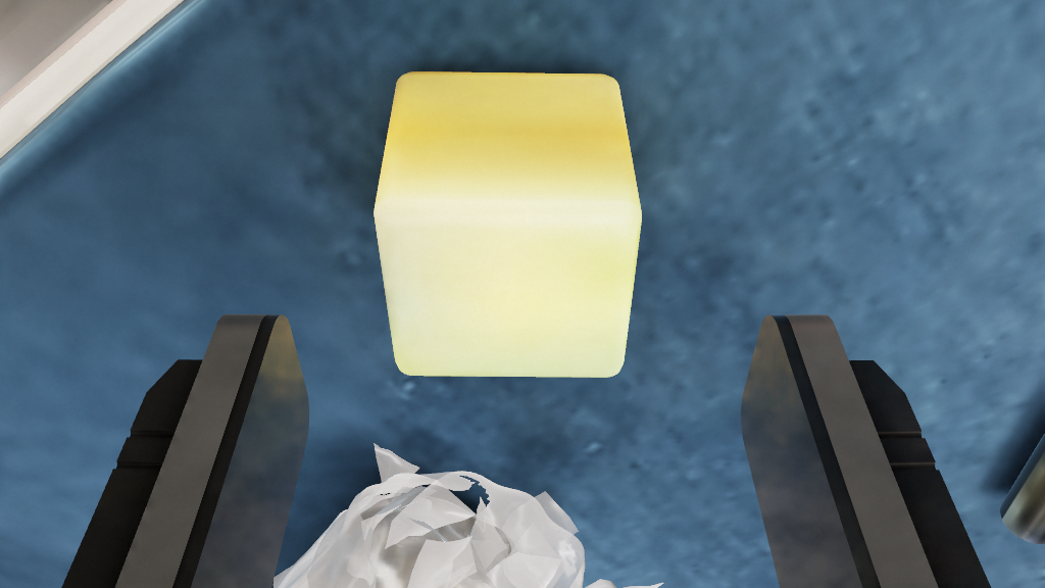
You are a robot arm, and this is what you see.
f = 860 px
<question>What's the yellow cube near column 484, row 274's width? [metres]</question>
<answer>My estimate is 0.035 metres.</answer>
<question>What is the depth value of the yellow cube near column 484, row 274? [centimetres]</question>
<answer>About 11.9 centimetres.</answer>
